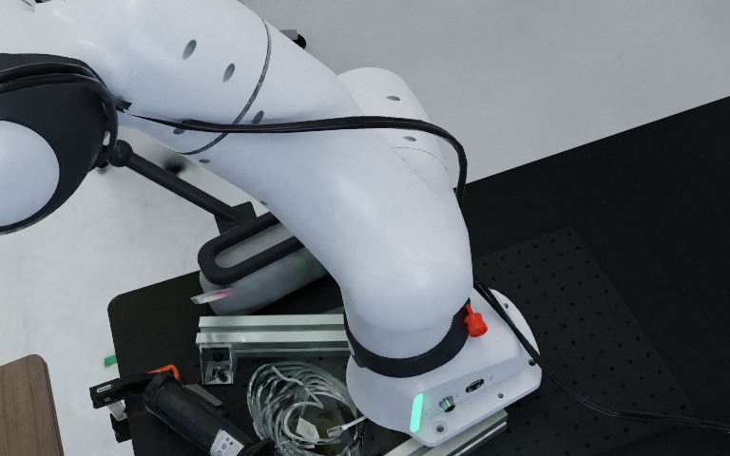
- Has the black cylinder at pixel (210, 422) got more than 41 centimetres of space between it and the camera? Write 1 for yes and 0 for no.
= 1
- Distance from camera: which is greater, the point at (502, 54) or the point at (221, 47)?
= point at (502, 54)
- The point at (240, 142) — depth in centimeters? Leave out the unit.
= 55
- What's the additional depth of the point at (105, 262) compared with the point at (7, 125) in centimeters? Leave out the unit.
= 167
